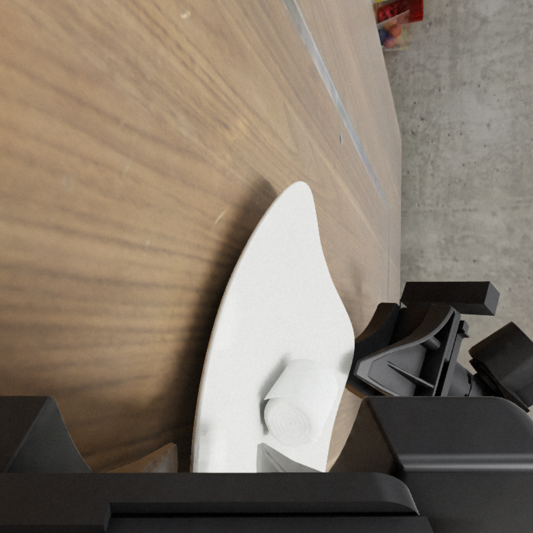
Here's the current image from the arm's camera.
What distance is the white bandage roll at pixel [284, 413] from the camera at, in centimetres? Return JSON.
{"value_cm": 23.0}

How long would the white bandage roll at pixel [284, 413] be if I held it up to a ruler, in centimetres? Return JSON.
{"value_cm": 5.3}

Does the white bandage roll at pixel [284, 413] fit in 7 cm of space side to side? Return JSON.
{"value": true}

